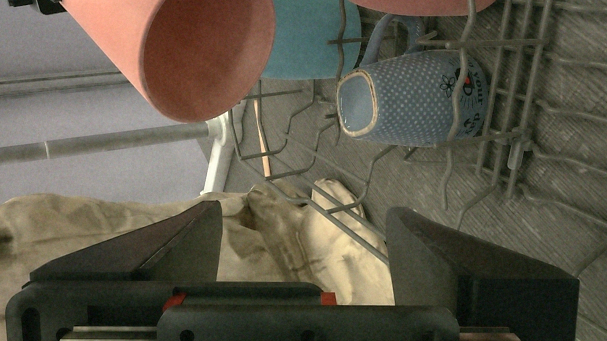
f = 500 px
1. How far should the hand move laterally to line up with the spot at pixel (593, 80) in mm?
167 right
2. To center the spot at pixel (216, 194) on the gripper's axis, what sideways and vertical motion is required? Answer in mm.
95 left, then 47 down
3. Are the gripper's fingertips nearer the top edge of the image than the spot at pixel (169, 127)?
no
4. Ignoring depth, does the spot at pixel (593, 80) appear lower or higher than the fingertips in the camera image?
higher
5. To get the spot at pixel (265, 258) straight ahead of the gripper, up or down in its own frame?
down
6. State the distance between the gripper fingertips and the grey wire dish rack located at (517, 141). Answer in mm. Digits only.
205
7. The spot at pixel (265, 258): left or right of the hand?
left
